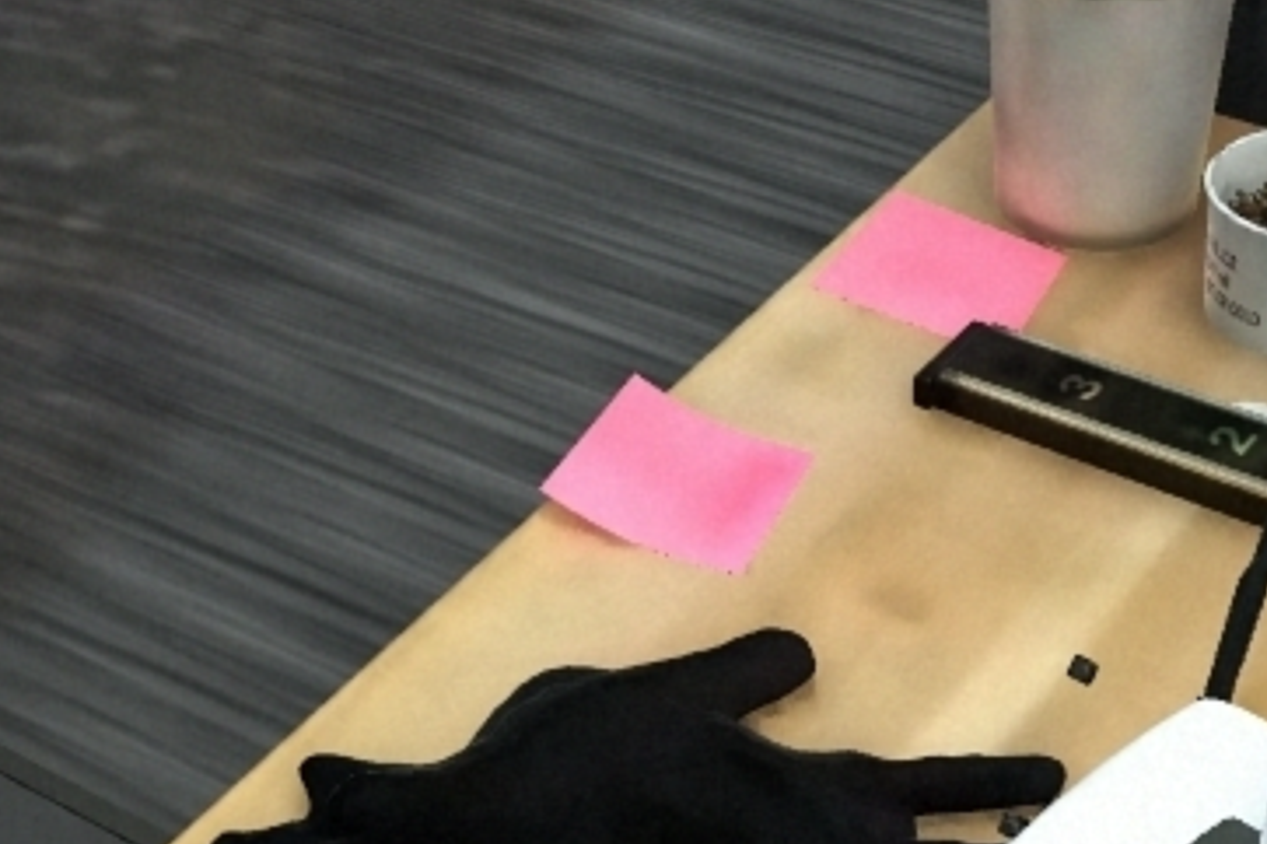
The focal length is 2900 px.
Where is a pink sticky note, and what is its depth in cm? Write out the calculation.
Position in the image: (726, 478)
Edge pixels: (585, 436), (774, 521)
Size in the image = sqrt((774 - 585)**2 + (521 - 436)**2) = 207 px
Real size ~ 7.6 cm
Distance from the camera = focal length * real size / size in the image = 2900 * 7.6 / 207 = 106.5 cm
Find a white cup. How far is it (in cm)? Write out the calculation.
Position in the image: (1086, 47)
Edge pixels: (990, 64), (1220, 64)
Size in the image = 1220 - 990 = 230 px
Real size ~ 8.7 cm
Distance from the camera = focal length * real size / size in the image = 2900 * 8.7 / 230 = 109.7 cm
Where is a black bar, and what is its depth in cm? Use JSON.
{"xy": [1226, 453], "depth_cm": 101.3}
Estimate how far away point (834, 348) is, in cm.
109.8
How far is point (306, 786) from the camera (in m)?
0.909
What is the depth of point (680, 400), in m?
1.076
